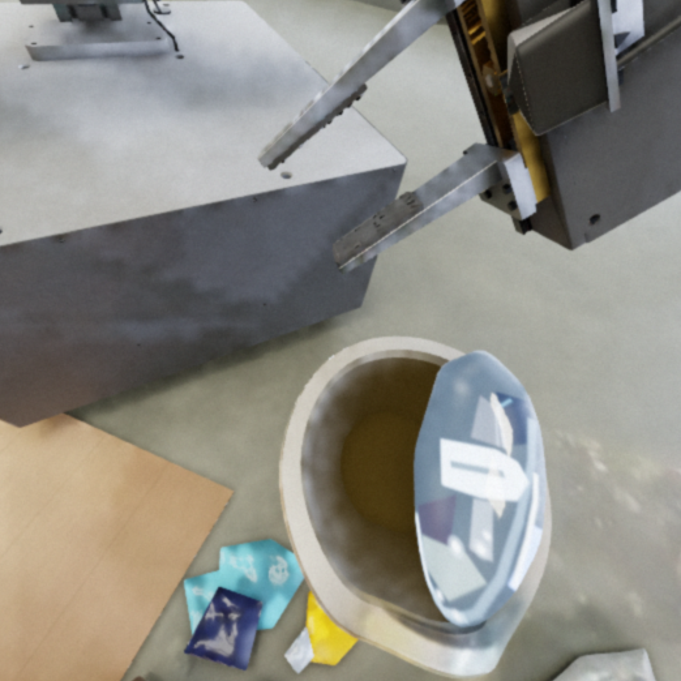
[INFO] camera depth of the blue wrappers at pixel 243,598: 15 in.
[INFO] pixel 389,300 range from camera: 27 in.
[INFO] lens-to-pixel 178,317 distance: 15 in.
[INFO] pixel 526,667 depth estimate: 16 in.
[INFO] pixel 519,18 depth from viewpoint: 4 in.
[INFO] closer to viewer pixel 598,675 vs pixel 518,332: Pixel 598,675.
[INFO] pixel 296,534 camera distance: 10 in.
